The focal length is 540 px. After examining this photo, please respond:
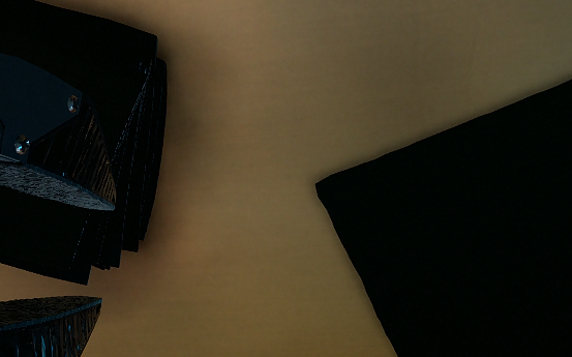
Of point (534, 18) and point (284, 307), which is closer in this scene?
point (534, 18)

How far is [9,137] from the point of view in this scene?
12.3 centimetres

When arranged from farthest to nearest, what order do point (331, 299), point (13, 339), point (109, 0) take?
point (331, 299) > point (109, 0) > point (13, 339)

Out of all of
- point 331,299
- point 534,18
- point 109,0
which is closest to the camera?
point 534,18

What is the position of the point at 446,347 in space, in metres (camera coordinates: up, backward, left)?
(-0.137, -0.436, -0.130)

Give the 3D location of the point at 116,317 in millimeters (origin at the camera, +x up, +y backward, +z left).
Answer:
(-122, -480, 150)

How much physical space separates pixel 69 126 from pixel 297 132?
0.804ft

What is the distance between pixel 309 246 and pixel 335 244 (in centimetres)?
2.0

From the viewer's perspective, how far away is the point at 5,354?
0.130 meters

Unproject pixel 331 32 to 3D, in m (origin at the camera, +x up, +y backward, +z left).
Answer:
(0.095, -0.352, -0.030)

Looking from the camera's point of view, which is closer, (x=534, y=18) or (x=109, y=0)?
(x=534, y=18)

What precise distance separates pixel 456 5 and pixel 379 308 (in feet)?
0.763

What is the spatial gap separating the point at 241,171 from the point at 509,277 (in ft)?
0.708

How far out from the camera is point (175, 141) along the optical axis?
0.401 meters

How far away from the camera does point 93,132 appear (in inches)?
6.42

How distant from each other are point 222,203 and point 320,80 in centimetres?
12.3

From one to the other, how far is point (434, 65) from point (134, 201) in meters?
0.239

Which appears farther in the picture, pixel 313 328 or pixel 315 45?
pixel 313 328

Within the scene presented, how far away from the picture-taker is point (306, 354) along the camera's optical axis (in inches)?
18.33

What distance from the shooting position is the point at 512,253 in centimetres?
39.3

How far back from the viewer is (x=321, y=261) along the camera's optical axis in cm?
42.5

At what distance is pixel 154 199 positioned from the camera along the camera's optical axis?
422 mm

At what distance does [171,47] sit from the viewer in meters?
0.372
